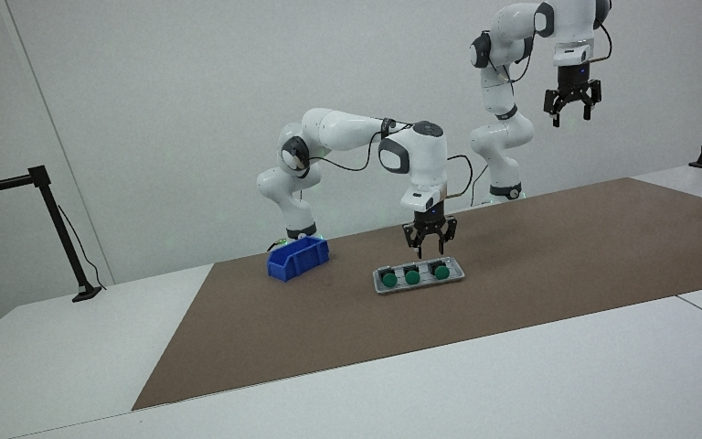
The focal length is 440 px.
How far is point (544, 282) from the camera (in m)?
1.04
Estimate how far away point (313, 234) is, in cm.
172.3
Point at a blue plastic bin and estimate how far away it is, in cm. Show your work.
Location: (292, 256)
Opposite edges: (267, 271), (327, 245)
Size in the image = √((327 - 267)² + (271 - 245)²) = 65 px
Physical size ≈ 21.0 cm
Depth = focal length × physical size / size in the image = 440 × 21.0 / 65 = 142.2 cm
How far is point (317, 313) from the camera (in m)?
1.11
